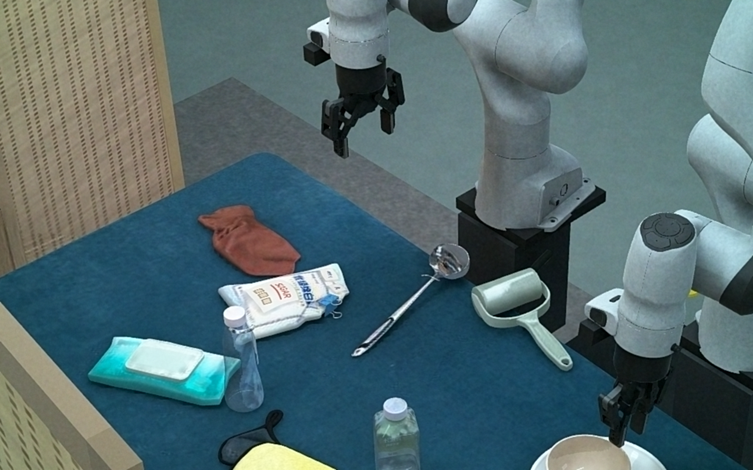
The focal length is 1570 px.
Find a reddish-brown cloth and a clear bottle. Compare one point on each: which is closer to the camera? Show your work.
Reddish-brown cloth: pixel (276, 252), depth ≈ 265.8 cm
Clear bottle: pixel (240, 366), depth ≈ 231.7 cm
Comparison: 231.7 < 265.8
Closer: clear bottle
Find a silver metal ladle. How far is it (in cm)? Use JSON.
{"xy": [457, 265], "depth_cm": 262.1}
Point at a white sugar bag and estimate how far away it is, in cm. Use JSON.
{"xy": [280, 293], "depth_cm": 253.7}
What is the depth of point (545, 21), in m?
2.454
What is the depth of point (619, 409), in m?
2.121
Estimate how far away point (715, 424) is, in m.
2.462
